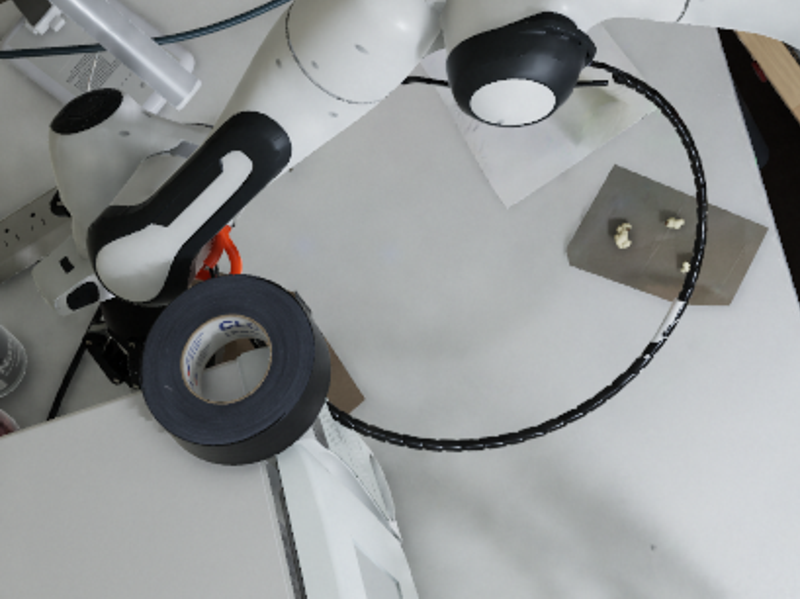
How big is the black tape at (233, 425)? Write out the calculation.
Actual size ~ 15.5 cm
Opposite edges: (150, 412), (318, 328)
Size in the image = sqrt((318 - 150)**2 + (412 - 328)**2) = 188 px
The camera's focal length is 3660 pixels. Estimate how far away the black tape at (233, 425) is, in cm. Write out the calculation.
Depth = focal length * actual size / size in the image = 3660 * 15.5 / 188 = 301.8 cm
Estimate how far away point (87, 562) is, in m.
3.049
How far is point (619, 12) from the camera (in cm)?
291.9
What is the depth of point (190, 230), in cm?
308.0
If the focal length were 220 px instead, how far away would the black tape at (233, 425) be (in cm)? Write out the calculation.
Depth = focal length * actual size / size in the image = 220 * 15.5 / 188 = 18.1 cm
